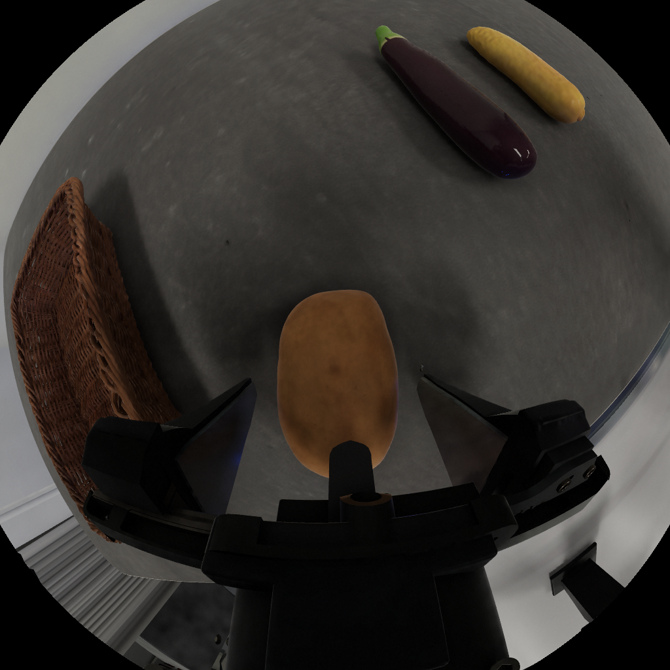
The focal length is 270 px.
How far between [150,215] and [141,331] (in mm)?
96

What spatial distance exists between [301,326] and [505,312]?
0.12m

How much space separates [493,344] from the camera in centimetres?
14.1

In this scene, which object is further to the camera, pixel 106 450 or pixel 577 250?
pixel 577 250

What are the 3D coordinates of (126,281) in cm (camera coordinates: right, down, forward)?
(-17.5, -4.5, 17.1)

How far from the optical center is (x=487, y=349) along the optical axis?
0.14m

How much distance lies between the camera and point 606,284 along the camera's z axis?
125 mm

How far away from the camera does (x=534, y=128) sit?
0.409 ft

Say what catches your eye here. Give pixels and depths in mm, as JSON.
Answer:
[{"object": "brown potato vegetable", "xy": [343, 379], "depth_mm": 95}, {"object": "brown wicker basket", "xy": [137, 395], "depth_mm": 130}, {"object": "purple eggplant vegetable", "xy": [426, 75], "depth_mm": 106}]

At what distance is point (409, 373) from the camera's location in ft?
0.49

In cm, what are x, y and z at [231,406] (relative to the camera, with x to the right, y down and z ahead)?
(-4.3, 2.9, 10.1)

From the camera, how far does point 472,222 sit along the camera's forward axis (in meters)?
0.14

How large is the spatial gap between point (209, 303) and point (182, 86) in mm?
258

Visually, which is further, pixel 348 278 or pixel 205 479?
pixel 348 278

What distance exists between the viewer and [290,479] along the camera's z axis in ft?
0.53

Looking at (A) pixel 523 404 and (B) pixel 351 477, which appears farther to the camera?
(A) pixel 523 404

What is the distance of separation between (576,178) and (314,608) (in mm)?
275

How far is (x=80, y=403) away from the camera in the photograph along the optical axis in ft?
0.58
